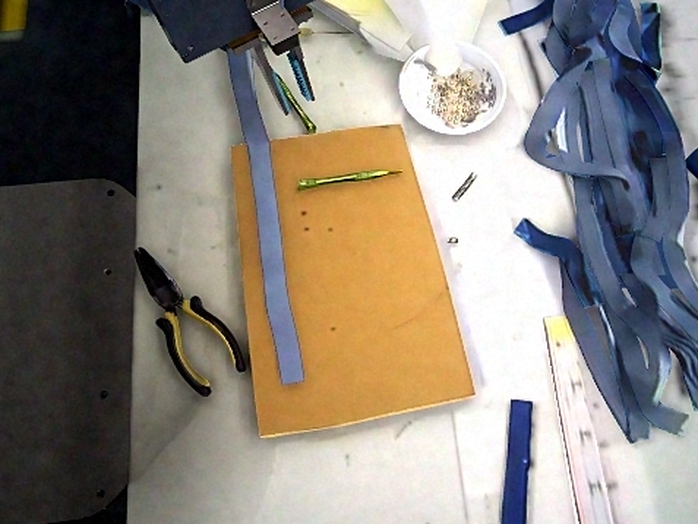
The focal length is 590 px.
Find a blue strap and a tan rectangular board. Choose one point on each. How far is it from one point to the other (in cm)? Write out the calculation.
Blue strap: at (242, 85), depth ≈ 60.3 cm
Tan rectangular board: at (385, 258), depth ≈ 55.2 cm
Gap in the image plane ≈ 23.0 cm
Depth gap = 60.3 − 55.2 = 5.1 cm
Total distance = √(gap in the image plane² + depth gap²) = √(23.0² + 5.1²) = 23.6 cm
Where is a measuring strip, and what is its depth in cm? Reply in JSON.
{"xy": [561, 362], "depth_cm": 54.5}
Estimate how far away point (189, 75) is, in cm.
63.0
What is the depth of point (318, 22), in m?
0.658
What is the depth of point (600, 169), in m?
0.591
